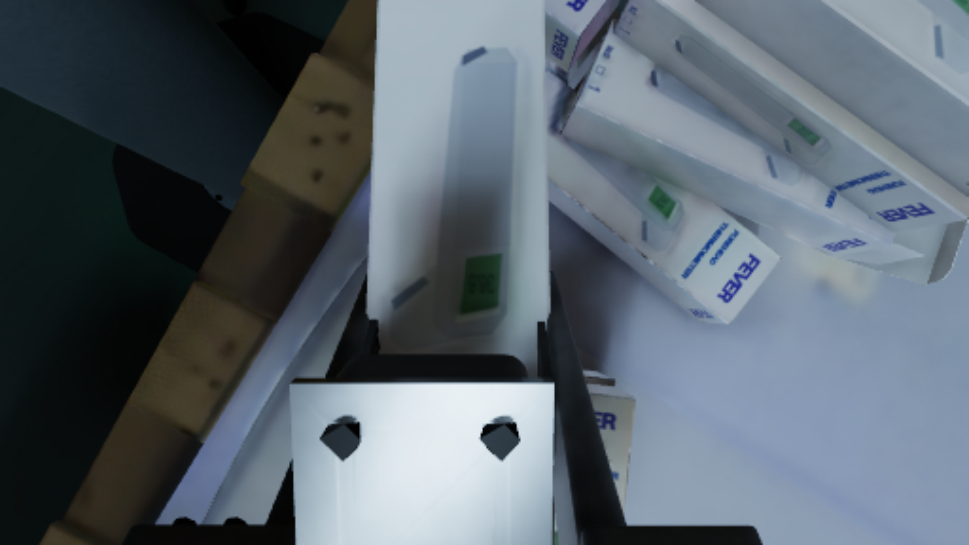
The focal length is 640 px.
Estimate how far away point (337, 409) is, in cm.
6.5
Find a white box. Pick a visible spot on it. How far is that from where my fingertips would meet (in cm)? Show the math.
Where the fingertips would meet: at (461, 309), depth ~ 18.1 cm
White box: at (659, 224), depth ~ 32.5 cm
Forward = object depth - fingertip depth = 32.5 - 18.1 = 14.4 cm
Right of the fingertips ~ 9.6 cm
Down from the fingertips ~ -3.5 cm
Distance = sqrt(forward**2 + right**2 + down**2) = sqrt(14.4**2 + 9.6**2 + (-3.5)**2) = 17.7 cm
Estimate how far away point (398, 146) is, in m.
0.164
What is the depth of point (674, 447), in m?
0.361
